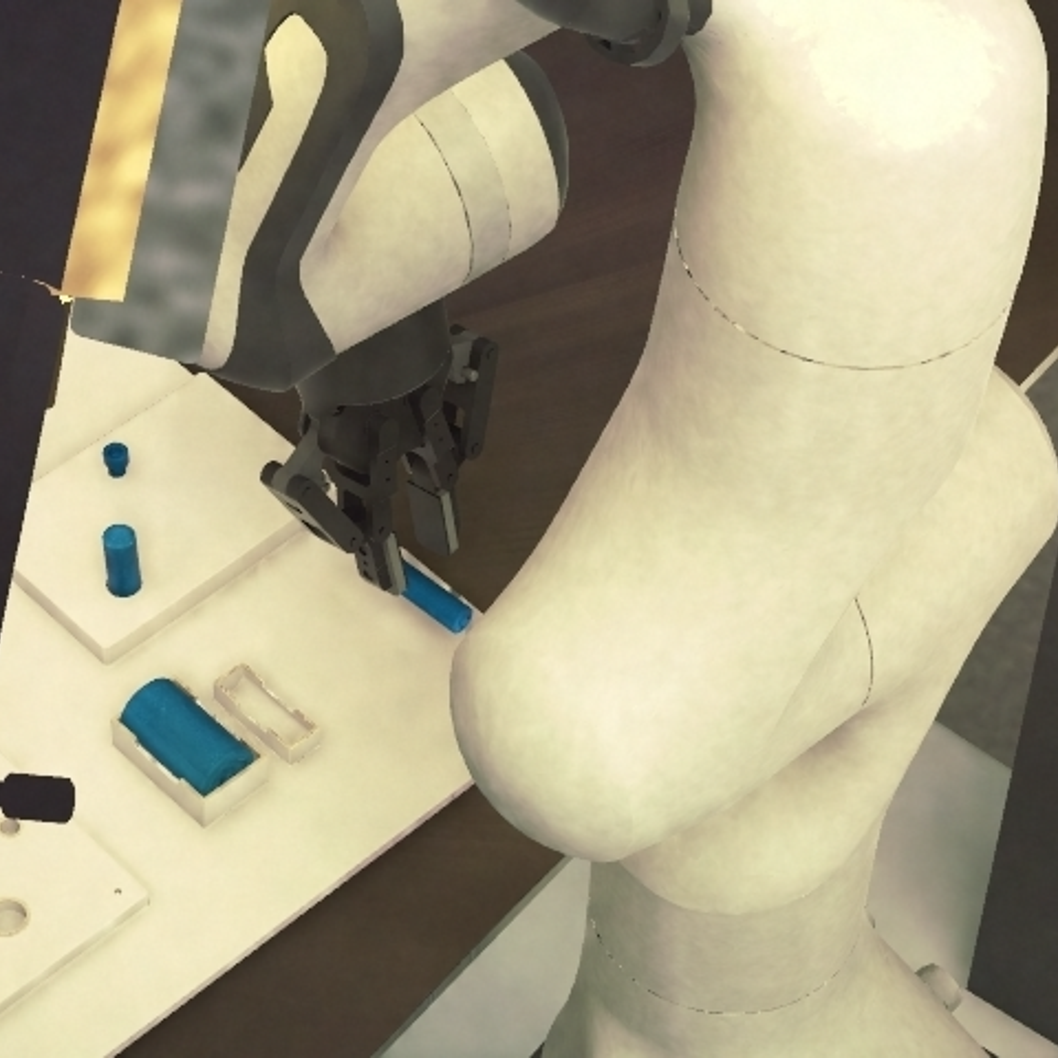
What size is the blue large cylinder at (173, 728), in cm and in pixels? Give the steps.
Physical span: about 6.0 cm
Edge pixels: (134, 693), (229, 778)
Apparent span = sqrt((229 - 134)^2 + (778 - 693)^2) = 127 px
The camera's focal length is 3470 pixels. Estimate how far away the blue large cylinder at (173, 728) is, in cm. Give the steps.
Distance from the camera = focal length * physical span / apparent span = 3470 * 6.0 / 127 = 163.9 cm
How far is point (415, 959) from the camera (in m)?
1.54
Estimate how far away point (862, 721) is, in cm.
127.1
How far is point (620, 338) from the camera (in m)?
1.79
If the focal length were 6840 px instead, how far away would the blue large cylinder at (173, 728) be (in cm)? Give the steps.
Distance from the camera = focal length * physical span / apparent span = 6840 * 6.0 / 127 = 323.1 cm
